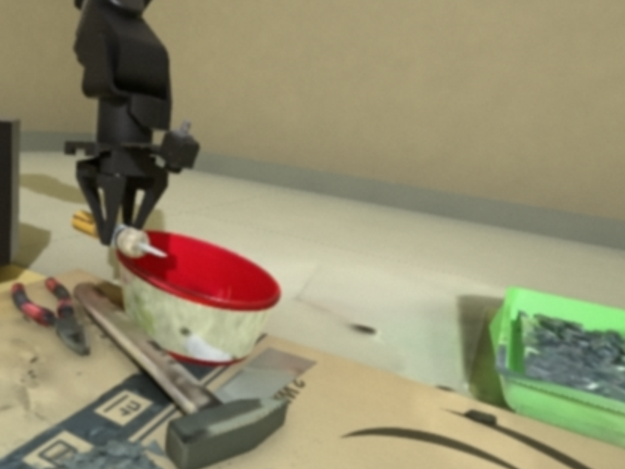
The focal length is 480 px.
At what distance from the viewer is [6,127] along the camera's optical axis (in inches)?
23.37

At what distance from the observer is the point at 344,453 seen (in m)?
0.440

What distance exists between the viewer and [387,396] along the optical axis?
55.6 centimetres

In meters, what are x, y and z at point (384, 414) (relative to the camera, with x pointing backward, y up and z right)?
(-0.518, -0.186, 0.067)

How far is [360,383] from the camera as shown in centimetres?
57.2

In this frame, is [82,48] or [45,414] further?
[82,48]

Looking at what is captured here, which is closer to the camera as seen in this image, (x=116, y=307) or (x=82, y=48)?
(x=82, y=48)

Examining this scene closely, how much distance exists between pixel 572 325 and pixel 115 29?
0.747m

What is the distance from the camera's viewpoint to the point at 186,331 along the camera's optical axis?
0.511 meters

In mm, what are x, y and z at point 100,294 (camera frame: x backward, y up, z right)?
(-598, -79, -284)

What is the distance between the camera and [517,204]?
2.040m

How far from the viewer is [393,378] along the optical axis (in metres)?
0.600

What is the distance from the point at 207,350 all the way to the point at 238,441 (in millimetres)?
147

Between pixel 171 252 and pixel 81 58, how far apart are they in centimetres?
29.6

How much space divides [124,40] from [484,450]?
512 millimetres

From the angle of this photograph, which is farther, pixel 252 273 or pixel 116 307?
pixel 252 273

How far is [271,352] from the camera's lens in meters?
0.590
